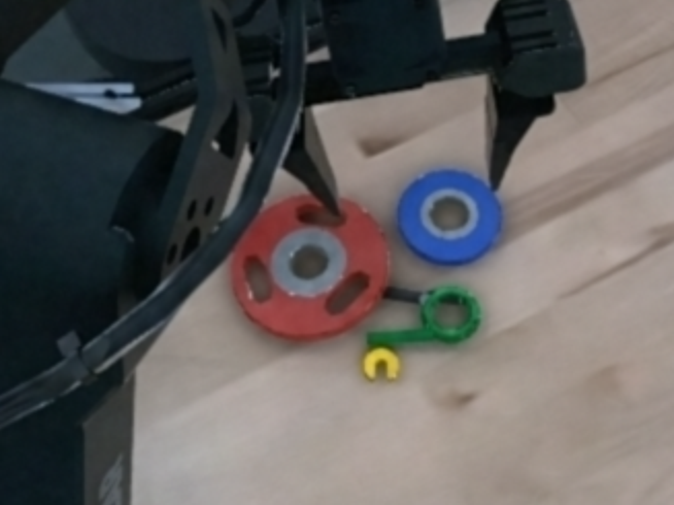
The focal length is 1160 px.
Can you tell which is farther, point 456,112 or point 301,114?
point 456,112

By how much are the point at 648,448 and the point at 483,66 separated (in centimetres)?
24.0

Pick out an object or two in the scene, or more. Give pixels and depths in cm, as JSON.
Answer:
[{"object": "collar", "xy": [450, 293], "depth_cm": 68.4}, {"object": "blue plate", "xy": [446, 190], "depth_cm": 71.7}, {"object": "red plate", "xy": [291, 310], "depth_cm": 68.1}]

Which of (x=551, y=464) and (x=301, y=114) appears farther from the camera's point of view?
(x=551, y=464)

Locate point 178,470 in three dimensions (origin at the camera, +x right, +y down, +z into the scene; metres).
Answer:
(-0.089, 0.122, 0.657)

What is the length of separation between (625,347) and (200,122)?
1.474 ft

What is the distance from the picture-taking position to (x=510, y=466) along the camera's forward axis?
65.0 cm

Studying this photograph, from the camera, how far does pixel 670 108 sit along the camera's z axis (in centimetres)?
74.7

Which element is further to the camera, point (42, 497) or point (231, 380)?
point (231, 380)

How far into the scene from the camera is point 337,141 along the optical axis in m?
0.747

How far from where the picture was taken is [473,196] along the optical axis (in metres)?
0.714

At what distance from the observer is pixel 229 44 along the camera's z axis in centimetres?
31.4

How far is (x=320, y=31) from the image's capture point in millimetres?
761

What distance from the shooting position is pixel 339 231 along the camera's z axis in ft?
2.300

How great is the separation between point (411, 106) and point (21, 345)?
48.4 cm

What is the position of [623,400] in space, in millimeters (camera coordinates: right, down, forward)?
(162, 84, 664)

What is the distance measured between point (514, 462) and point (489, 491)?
22 millimetres

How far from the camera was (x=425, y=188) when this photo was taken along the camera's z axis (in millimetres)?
718
